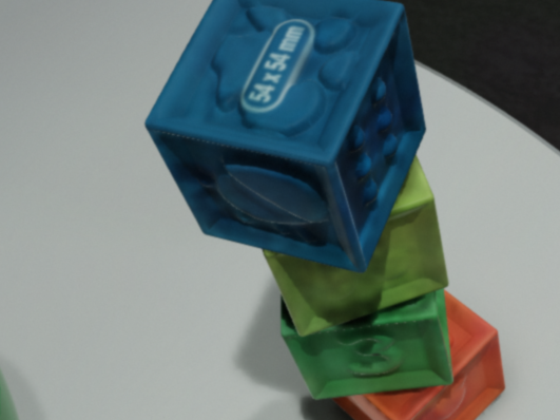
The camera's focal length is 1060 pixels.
Question: What's the depth to the blue block located at 313,118? Roughly is fine. Tell me briefly.
Answer: About 0.27m from the camera.

Question: Estimate the camera's range to the point at 111,98. Roughly is fine. Tell me briefly.
Answer: Somewhere near 0.59m.

Question: Work out how far the point at 324,53 is from the camera's viewpoint. Roughly is fine. Tell me briefly.
Answer: Close to 0.28m.

